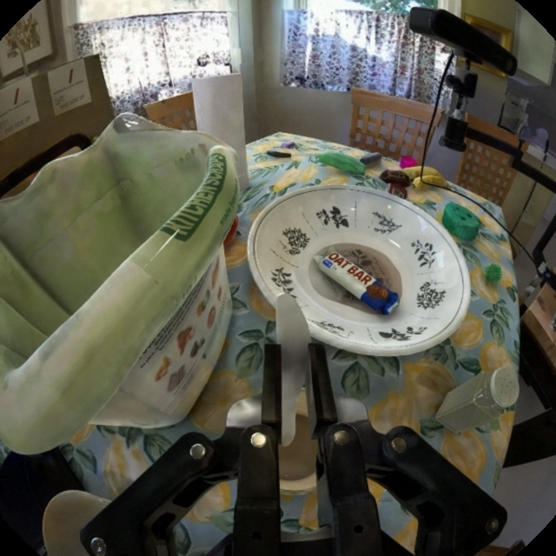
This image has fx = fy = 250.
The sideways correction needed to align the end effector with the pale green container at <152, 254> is 7.2 centimetres to the left.
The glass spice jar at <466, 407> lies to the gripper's right.
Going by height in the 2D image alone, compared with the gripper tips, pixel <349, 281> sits higher.
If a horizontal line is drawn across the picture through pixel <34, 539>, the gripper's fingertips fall above it.
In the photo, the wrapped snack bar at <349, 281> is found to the right of the gripper.
